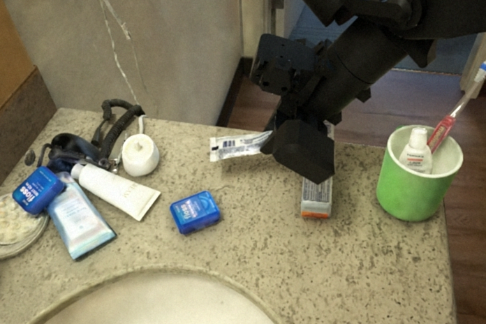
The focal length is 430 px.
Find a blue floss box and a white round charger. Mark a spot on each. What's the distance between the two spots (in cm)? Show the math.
Blue floss box: pixel (201, 206), depth ≈ 50.8 cm
White round charger: pixel (138, 162), depth ≈ 54.8 cm
Difference in the image plane ≈ 9.7 cm
Depth difference = 54.8 - 50.8 = 4.0 cm
Straight-line distance = sqrt(difference in the image plane^2 + depth difference^2) = sqrt(9.7^2 + 4.0^2) = 10.5 cm
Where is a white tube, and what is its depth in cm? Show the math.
Pixel: (112, 189)
Opposite edges: (83, 167), (149, 206)
Apparent size = sqrt((149 - 83)^2 + (206 - 167)^2) = 77 px
Actual size ≈ 9.7 cm
Depth = focal length * actual size / apparent size = 430 * 9.7 / 77 = 54.2 cm
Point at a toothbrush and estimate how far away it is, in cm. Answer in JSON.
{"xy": [448, 125], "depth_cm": 46.3}
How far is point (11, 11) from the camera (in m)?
0.57
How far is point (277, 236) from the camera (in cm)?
49.6
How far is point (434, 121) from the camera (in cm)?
183.6
